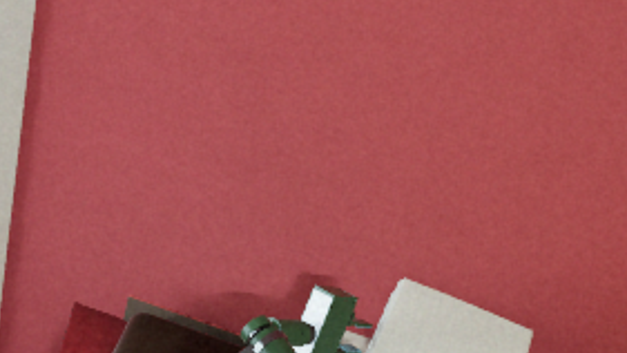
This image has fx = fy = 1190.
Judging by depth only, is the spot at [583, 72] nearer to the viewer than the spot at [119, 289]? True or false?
True

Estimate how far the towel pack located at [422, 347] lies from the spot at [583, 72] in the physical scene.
Approx. 0.51 m

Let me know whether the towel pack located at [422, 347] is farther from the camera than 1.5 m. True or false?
True

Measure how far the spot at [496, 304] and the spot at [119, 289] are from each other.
Approx. 0.72 m

